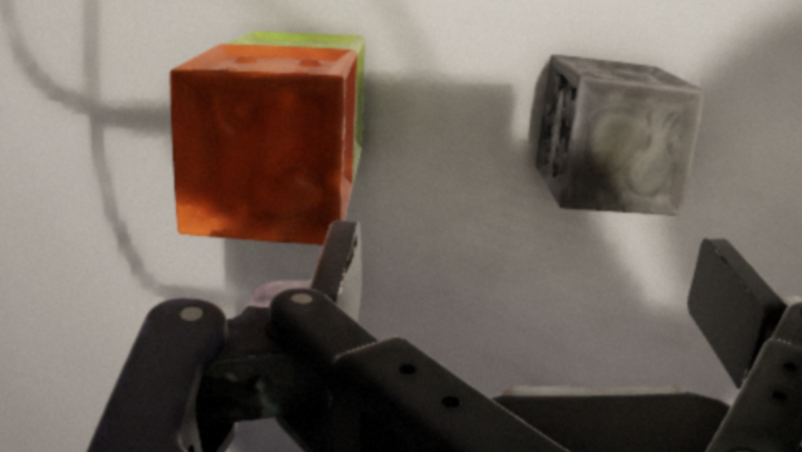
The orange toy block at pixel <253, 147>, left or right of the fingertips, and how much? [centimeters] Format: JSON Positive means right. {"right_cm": -7.9}
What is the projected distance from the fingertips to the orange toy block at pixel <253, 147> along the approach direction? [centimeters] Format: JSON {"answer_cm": 3.1}
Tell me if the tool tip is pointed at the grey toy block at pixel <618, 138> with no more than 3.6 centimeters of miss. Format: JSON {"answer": false}
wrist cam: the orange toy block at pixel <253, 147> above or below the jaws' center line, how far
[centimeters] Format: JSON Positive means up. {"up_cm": 1.7}
